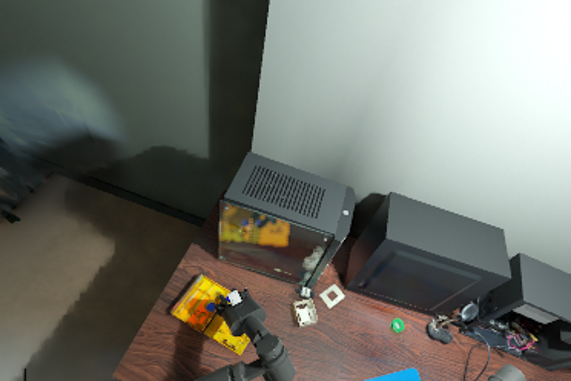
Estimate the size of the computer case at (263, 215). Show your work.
True size ≈ 35.5 cm
Edge pixels: (219, 200), (341, 243)
Size in pixels = sqrt((341 - 219)^2 + (243 - 200)^2) = 129 px
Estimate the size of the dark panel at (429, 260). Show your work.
True size ≈ 47.4 cm
Edge pixels: (359, 237), (500, 284)
Size in pixels = sqrt((500 - 359)^2 + (284 - 237)^2) = 149 px
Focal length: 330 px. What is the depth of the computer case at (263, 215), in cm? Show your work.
Depth = focal length * true size / size in pixels = 330 * 35.5 / 129 = 90.8 cm
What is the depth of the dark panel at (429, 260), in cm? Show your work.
Depth = focal length * true size / size in pixels = 330 * 47.4 / 149 = 105.0 cm
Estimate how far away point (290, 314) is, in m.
1.158
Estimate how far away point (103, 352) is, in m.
1.566
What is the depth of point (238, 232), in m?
1.019
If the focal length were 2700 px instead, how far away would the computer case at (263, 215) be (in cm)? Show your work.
Depth = focal length * true size / size in pixels = 2700 * 35.5 / 129 = 743.0 cm
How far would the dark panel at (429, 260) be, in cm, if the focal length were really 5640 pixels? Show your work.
Depth = focal length * true size / size in pixels = 5640 * 47.4 / 149 = 1794.2 cm
